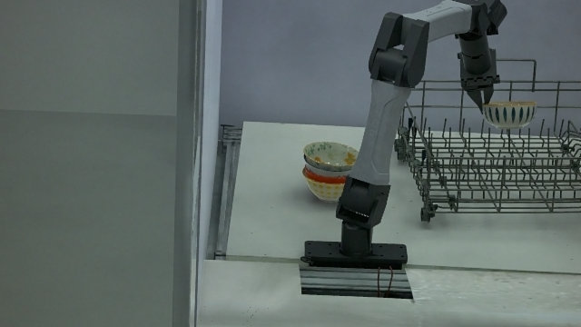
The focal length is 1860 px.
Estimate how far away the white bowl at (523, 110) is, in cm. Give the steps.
Physical span ~ 10.5 cm
Opposite edges: (484, 114), (535, 114)
Apparent span = 535 - 484 = 51 px
Distance from the camera = focal length * physical span / apparent span = 1860 * 10.5 / 51 = 382.9 cm
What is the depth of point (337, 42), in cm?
420.9
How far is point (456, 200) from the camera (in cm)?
380.2
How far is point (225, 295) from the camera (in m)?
3.458
